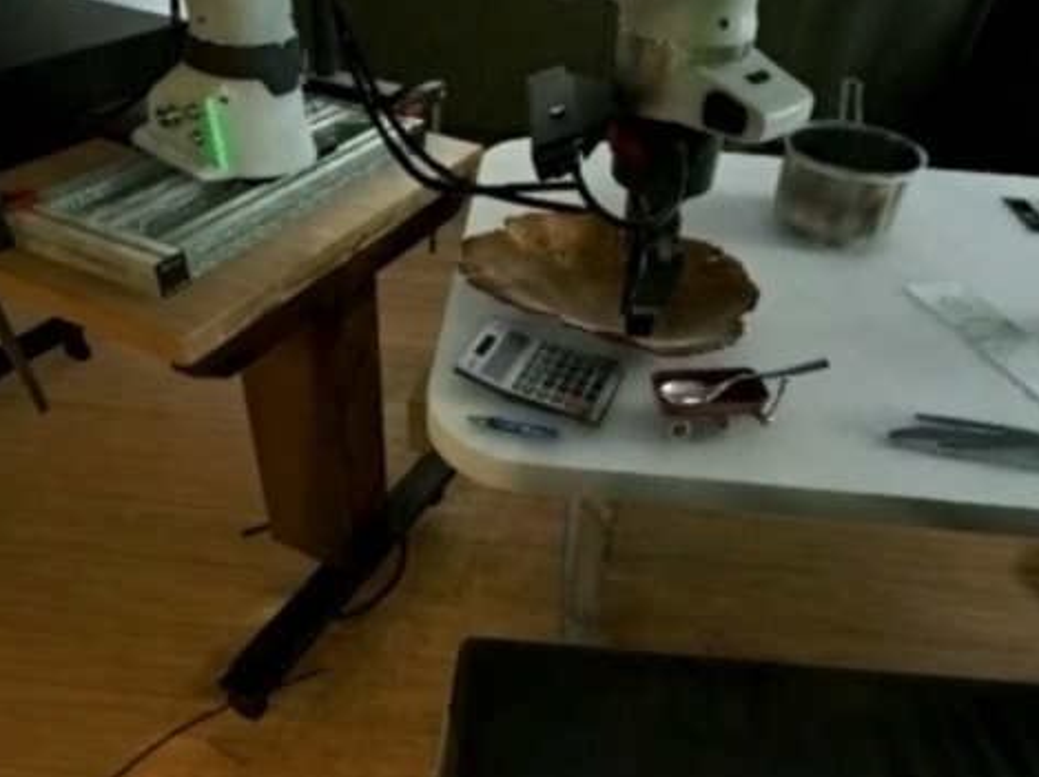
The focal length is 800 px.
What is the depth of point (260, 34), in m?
0.853
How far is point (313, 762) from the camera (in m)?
1.233
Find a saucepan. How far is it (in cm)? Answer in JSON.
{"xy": [862, 178], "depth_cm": 95.2}
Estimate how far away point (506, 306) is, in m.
0.875
